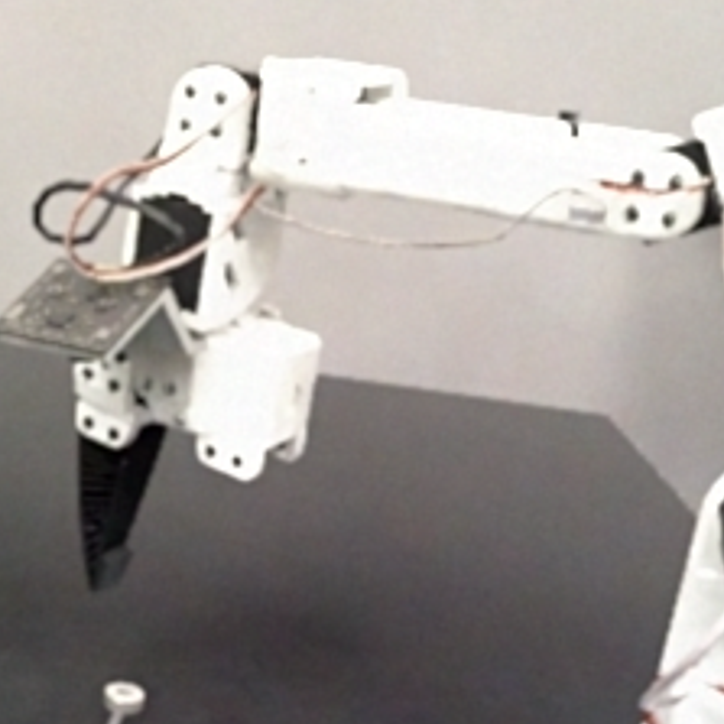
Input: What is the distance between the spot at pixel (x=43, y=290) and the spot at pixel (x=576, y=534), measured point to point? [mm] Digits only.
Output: 452
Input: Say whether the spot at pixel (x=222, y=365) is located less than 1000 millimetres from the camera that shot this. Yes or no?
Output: Yes
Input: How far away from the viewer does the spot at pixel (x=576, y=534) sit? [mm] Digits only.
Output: 937
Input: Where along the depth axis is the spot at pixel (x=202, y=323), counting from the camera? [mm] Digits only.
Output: 570
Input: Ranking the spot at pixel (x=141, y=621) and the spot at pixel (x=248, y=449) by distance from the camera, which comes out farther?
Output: spot at pixel (x=141, y=621)
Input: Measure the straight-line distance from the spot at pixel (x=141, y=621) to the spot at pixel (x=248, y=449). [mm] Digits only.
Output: 167
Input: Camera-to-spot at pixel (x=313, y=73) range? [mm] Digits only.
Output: 559
